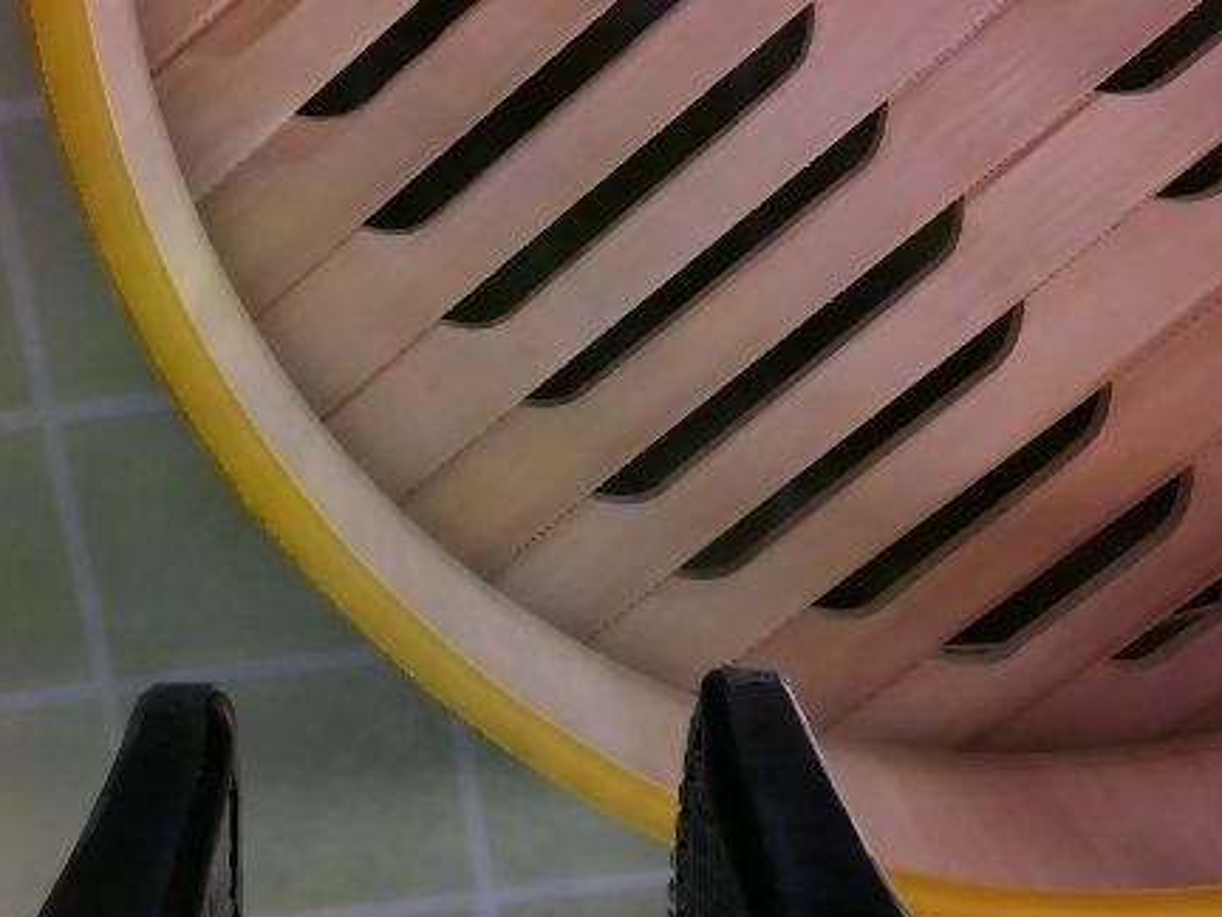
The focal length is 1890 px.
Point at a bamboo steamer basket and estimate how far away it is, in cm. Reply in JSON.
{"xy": [445, 485], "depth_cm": 22.2}
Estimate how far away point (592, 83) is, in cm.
20.7
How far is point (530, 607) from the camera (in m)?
0.227
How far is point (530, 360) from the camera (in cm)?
21.7
